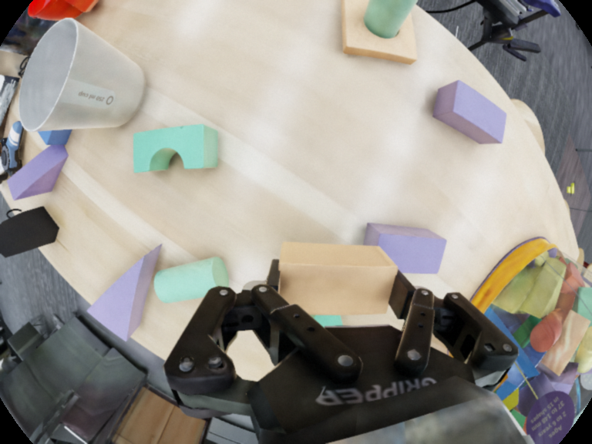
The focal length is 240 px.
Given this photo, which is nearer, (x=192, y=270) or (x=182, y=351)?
(x=182, y=351)

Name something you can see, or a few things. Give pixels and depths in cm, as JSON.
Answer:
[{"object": "small green cylinder block", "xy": [199, 274], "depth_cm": 20.8}, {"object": "purple wedge block", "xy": [42, 173], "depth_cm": 18.0}, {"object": "cup", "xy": [96, 93], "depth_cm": 12.3}, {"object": "green arch block", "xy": [183, 139], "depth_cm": 17.5}, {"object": "orange block", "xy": [309, 264], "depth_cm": 13.7}]

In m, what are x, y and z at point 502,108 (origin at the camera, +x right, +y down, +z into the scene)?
(0.264, -0.145, 0.197)

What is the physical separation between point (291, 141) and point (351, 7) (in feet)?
0.514

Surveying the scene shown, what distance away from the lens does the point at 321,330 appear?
0.079 metres

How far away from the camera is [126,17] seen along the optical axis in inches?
6.50

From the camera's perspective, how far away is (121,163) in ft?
0.703

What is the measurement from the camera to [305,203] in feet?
0.747

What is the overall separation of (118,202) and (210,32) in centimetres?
21.7

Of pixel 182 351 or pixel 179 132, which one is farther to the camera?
pixel 179 132

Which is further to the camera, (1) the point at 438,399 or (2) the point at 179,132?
(2) the point at 179,132

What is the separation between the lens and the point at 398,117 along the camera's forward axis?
20.6 cm

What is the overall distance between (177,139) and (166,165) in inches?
1.99

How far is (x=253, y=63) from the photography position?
193mm

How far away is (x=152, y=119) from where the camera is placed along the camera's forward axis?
204 millimetres

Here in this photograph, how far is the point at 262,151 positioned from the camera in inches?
8.47

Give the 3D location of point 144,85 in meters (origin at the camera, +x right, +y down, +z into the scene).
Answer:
(-0.162, -0.146, 0.188)

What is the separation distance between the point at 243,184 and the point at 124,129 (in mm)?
160
